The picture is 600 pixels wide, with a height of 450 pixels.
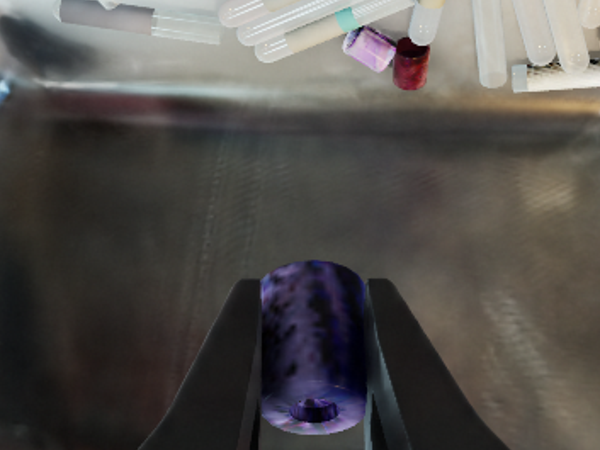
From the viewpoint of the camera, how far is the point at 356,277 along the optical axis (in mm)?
133

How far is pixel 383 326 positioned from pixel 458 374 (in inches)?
10.97

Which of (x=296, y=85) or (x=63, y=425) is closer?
(x=63, y=425)

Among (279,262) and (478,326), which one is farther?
(279,262)

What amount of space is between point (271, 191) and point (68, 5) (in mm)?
124

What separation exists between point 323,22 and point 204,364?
32.1 cm

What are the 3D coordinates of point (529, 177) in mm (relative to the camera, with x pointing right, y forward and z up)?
(106, 435, 22)

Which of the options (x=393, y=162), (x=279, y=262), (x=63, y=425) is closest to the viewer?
(x=63, y=425)

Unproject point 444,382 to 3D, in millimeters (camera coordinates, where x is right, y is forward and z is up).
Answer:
(15, 98, -16)

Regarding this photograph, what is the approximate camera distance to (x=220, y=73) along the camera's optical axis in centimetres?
45.0

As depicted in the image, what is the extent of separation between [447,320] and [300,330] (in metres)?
0.28

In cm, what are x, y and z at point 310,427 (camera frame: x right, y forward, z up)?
(0.1, 12.9, -2.7)

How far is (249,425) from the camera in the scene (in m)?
0.10

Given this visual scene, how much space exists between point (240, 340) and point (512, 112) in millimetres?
355

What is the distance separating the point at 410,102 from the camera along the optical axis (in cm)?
44.5

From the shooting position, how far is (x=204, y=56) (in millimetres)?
443

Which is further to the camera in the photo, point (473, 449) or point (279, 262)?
point (279, 262)

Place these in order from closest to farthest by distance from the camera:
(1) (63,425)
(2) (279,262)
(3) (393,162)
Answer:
(1) (63,425) → (2) (279,262) → (3) (393,162)

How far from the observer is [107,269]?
42.4 centimetres

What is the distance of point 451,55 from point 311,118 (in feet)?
0.24

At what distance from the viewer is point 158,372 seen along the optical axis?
0.39 metres

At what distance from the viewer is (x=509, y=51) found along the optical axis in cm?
41.7

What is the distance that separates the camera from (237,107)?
459 mm
